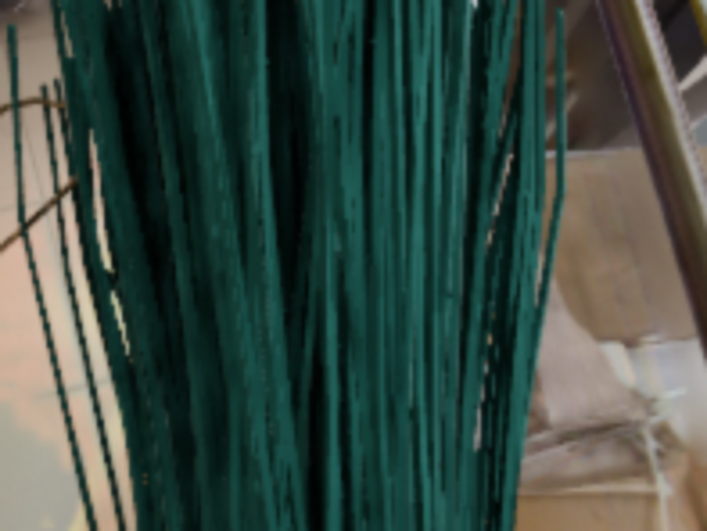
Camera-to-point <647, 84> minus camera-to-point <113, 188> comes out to 8.1cm.
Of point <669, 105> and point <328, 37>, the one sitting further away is point <669, 105>.
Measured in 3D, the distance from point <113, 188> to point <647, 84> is 12.1cm.
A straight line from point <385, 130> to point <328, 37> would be 1.1cm long.
